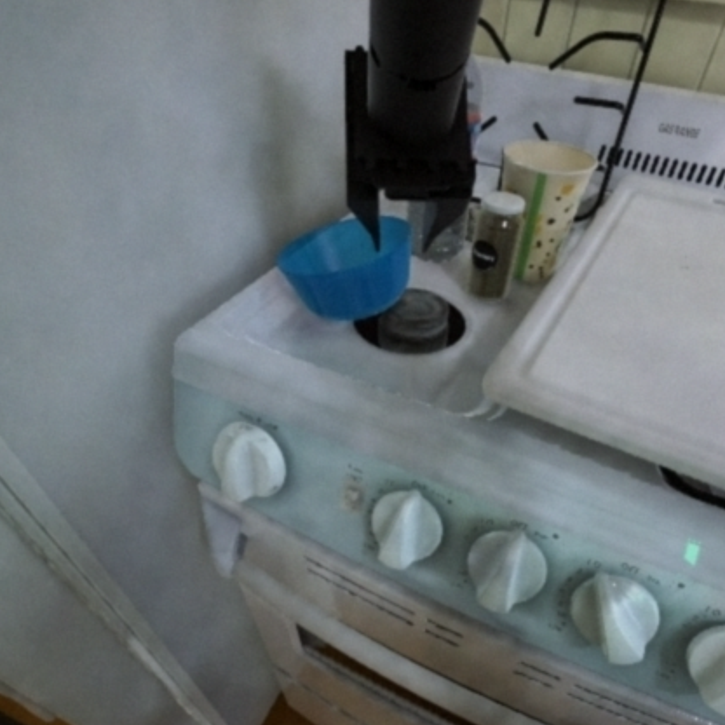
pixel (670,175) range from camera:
24.1 inches.
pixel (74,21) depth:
13.3 inches.
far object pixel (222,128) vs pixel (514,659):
Pixel (222,128).
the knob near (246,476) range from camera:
14.3 inches.
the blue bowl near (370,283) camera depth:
16.1 inches.
